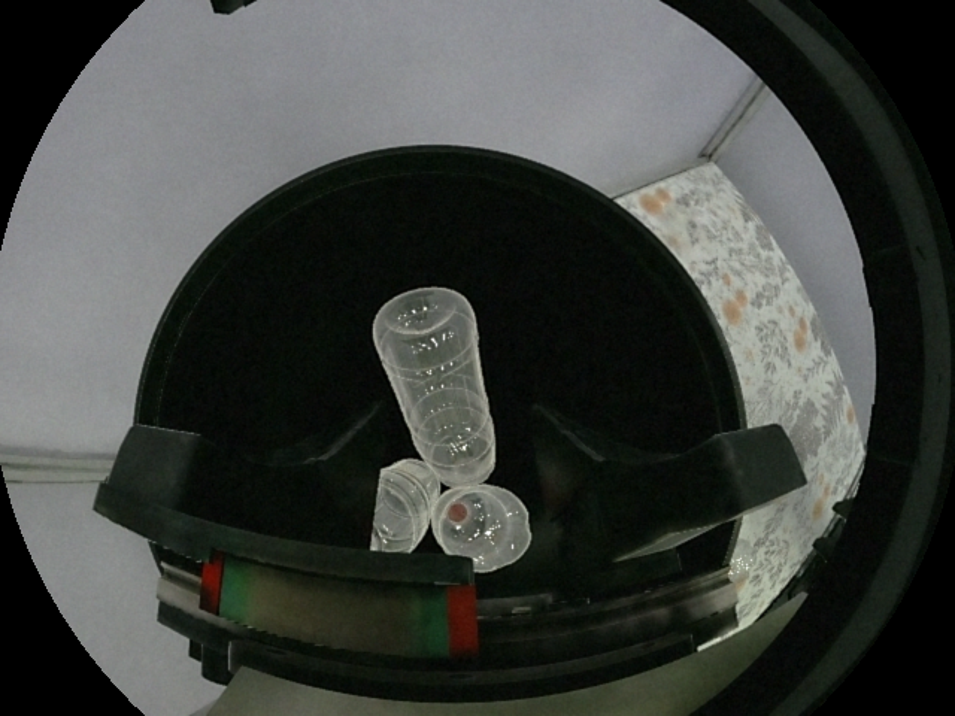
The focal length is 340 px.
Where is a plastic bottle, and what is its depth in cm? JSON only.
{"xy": [443, 331], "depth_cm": 17.0}
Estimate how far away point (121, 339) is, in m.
0.182
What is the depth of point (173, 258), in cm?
17.5
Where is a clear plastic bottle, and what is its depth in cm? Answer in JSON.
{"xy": [463, 510], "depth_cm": 19.8}
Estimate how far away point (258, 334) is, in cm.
15.0
